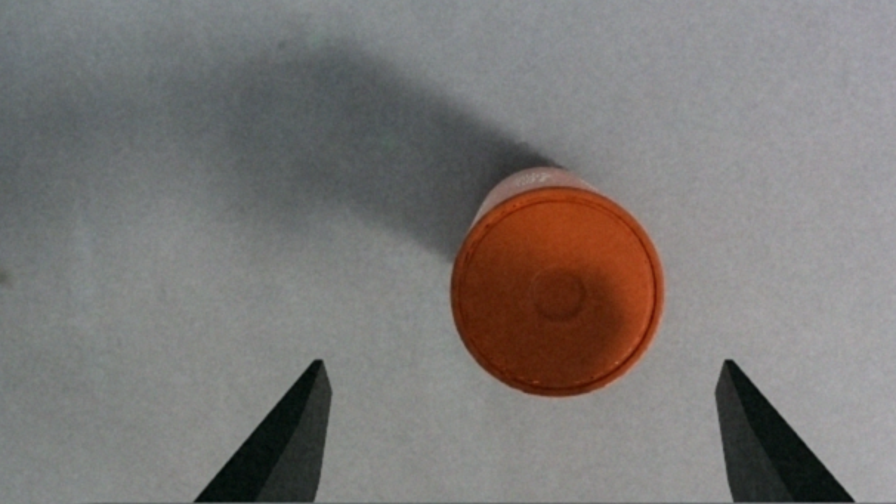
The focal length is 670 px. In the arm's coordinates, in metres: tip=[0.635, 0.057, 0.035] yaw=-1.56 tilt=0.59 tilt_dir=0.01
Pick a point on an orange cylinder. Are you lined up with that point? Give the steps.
Orange cylinder: pixel (596, 309)
Where the gripper would land: (523, 349)
Error right in the picture ≈ 0.016 m
Error up in the picture ≈ 0.009 m
Picture right, in the arm's axes = (cos(yaw), sin(yaw)) = (cos(-1.56), sin(-1.56)) = (0.011, -1.000)
Picture up, in the arm's axes = (-sin(yaw), cos(yaw)) = (1.000, 0.011)
Move = error right · picture right + error up · picture up = 0.016 · (0.011, -1.000) + 0.009 · (1.000, 0.011) = (0.009, -0.016) m
Target = tip + move = (0.635, 0.057) + (0.009, -0.016) = (0.644, 0.041) m
Distance to move = √(0.009² + (-0.016)²) = 0.018 m
Lined up (within 0.02 m)? 0.018 < 0.02, so yes
